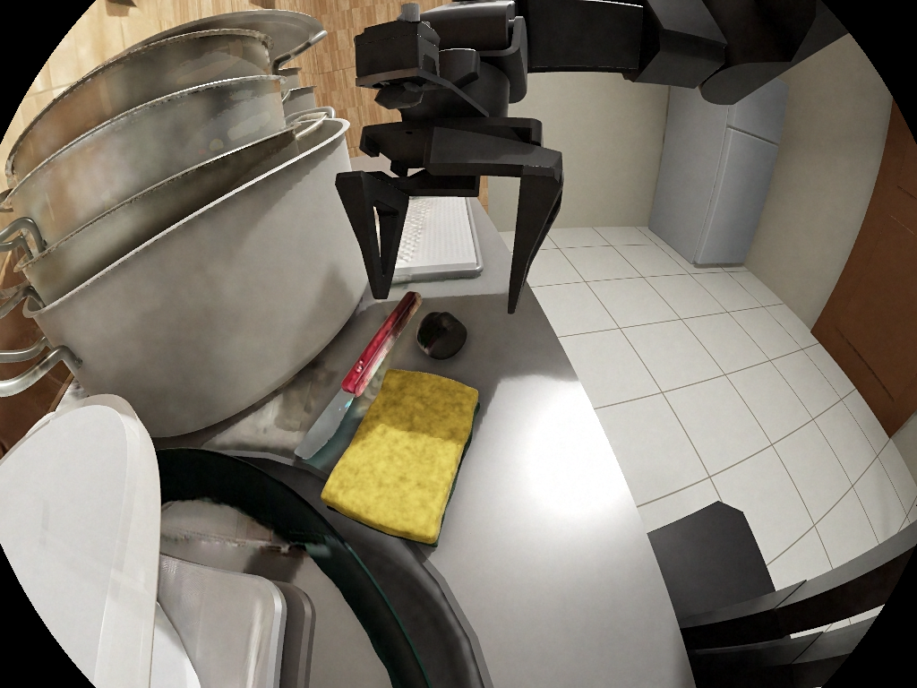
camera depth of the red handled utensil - 0.25 m
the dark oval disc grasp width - 0.04 m
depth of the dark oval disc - 0.25 m
